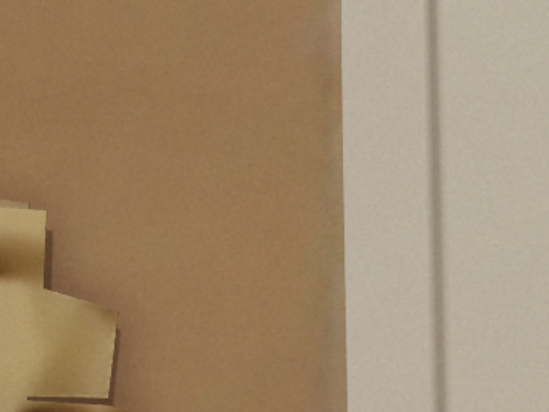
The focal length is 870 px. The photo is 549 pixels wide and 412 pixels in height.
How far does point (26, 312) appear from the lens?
0.122 meters

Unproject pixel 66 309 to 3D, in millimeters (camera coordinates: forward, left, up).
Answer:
(122, 29, -15)

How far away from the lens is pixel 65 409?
0.118 meters

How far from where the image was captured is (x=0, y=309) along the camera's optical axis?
0.400 feet

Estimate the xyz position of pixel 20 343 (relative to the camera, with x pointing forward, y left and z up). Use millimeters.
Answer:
(120, 36, -19)

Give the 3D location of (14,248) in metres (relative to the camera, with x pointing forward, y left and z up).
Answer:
(0.125, 0.038, -0.006)

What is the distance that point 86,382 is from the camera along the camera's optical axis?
0.119 metres

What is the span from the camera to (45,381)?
0.119m

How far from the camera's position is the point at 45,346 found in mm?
120

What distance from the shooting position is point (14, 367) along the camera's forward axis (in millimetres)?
119

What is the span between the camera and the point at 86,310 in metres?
0.122

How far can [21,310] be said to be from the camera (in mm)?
122
